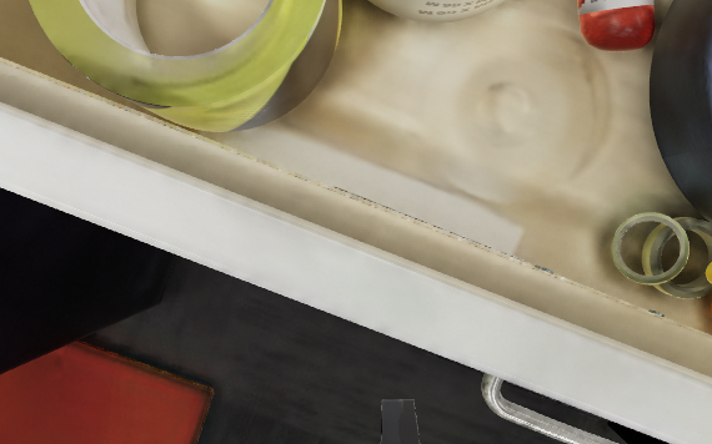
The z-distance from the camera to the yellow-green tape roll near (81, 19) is 20.8 centimetres.
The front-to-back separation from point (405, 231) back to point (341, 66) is 7.8 centimetres.
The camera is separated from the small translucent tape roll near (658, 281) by 23.6 centimetres.
